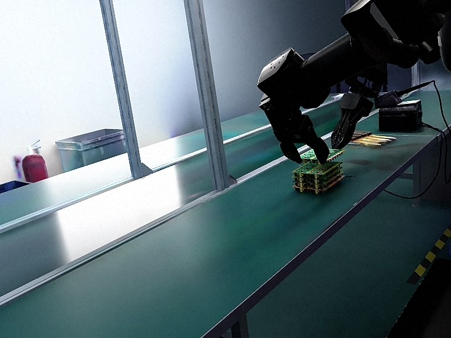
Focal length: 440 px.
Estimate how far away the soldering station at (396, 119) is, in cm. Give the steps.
Physical size ≈ 16.4 cm
Endpoints: (378, 120), (421, 118)
Size in pixels = √((421 − 378)² + (120 − 118)²) = 43 px
Distance from the camera = focal length × physical size ÷ size in pixels = 440 × 16.4 ÷ 43 = 167.8 cm
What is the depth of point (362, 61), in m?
0.783
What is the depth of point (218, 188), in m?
1.286
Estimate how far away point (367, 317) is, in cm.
182.8
